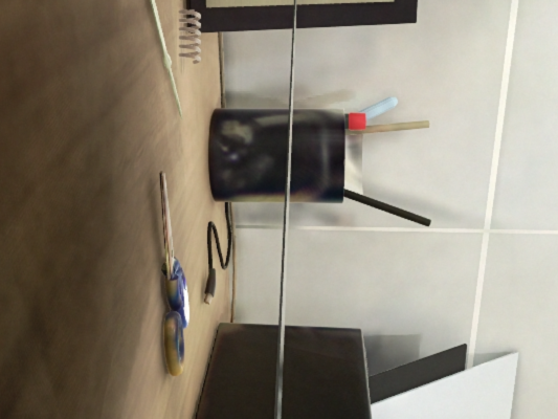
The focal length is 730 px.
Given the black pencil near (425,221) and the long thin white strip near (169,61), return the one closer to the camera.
The long thin white strip.

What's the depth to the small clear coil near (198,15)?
0.475 metres.

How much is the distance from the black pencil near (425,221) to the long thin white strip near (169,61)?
0.302 metres.

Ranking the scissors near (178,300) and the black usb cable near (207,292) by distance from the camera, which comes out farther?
The black usb cable.

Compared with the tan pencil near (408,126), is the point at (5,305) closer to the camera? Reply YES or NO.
YES.

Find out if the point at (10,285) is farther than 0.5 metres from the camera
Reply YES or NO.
NO.

